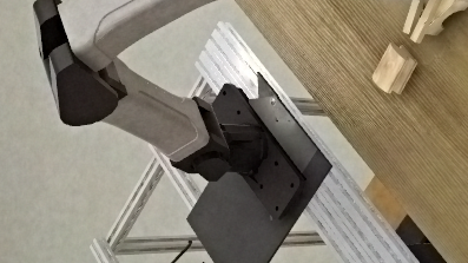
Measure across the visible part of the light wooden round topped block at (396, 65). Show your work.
Real span ≈ 5.8 cm
Edge pixels: (383, 90), (406, 48)
Span in the image = √((406 − 383)² + (90 − 48)²) = 48 px
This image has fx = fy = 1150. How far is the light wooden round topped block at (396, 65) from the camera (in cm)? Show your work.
Depth = focal length × real span / span in the image = 1150 × 5.8 / 48 = 139.0 cm
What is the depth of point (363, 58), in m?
1.416
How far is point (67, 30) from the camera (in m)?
1.136
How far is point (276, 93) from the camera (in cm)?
151.8
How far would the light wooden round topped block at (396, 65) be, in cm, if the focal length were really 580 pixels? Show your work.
Depth = focal length × real span / span in the image = 580 × 5.8 / 48 = 70.1 cm
